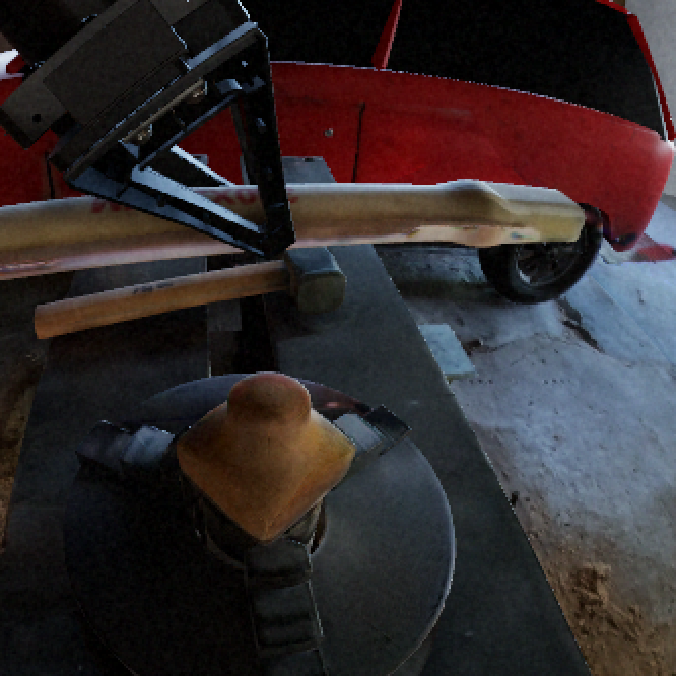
1. Depth reading at the pale wooden handle at pixel column 39, row 250?
A) 225 mm
B) 525 mm
C) 343 mm
D) 147 mm
D) 147 mm
2. am i right that the grey mallet at pixel column 309, row 277 is further from camera than the surface at column 155, row 512
A) Yes
B) No
A) Yes
3. Work out how far the orange wooden block at pixel column 275, row 486 is from the camera's viewpoint.
A) 162 mm
B) 230 mm
A) 162 mm
4. Guess how far the surface at column 31, row 94 is from the lens.
A) 55 mm
B) 90 mm
C) 34 mm
B) 90 mm
5. How far off is the surface at column 275, row 268 from whoever took this picture?
A) 458 mm
B) 760 mm
C) 1260 mm
A) 458 mm
